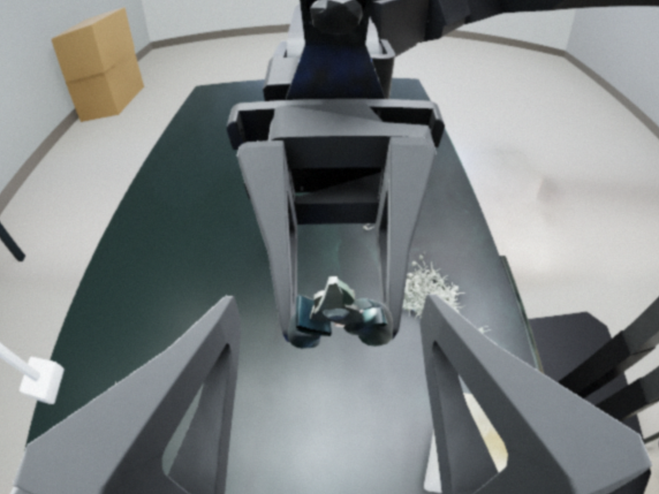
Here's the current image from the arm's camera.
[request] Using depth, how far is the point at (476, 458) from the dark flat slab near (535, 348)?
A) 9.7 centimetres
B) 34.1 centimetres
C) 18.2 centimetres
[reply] B
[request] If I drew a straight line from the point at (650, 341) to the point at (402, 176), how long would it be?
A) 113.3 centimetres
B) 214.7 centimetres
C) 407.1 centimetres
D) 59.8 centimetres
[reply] D
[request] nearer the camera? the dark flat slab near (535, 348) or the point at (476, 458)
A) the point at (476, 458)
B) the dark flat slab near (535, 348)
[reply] A
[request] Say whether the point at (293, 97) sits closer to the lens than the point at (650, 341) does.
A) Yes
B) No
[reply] A
